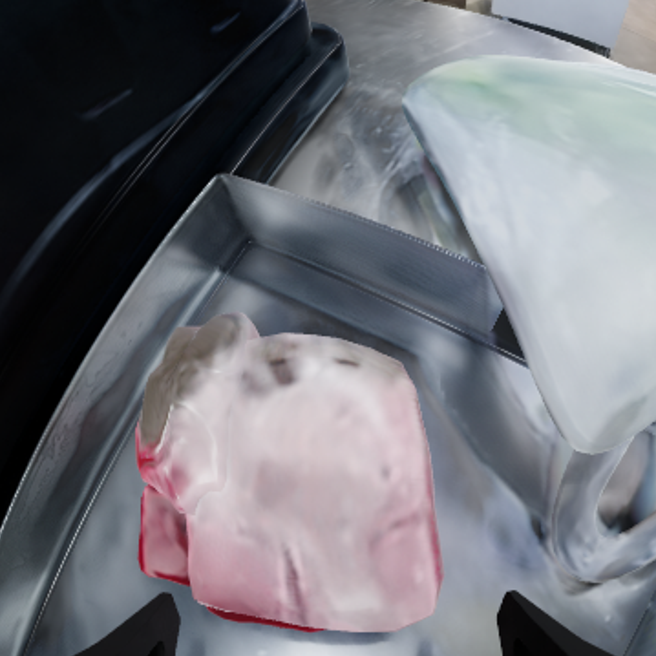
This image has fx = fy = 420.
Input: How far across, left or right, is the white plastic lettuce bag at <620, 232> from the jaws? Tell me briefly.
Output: About 100 millimetres to the right, I think.
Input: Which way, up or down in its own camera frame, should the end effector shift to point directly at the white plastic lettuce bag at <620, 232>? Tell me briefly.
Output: Up, in the camera frame.
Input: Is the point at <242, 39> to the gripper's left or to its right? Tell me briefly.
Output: Should be left.
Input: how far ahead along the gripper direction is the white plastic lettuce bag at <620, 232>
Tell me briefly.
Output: About 51 millimetres, forward only.
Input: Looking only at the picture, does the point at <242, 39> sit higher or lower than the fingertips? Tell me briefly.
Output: In the picture, the point at <242, 39> appears higher than the fingertips.
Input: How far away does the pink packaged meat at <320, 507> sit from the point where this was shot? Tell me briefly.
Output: Around 151 millimetres.
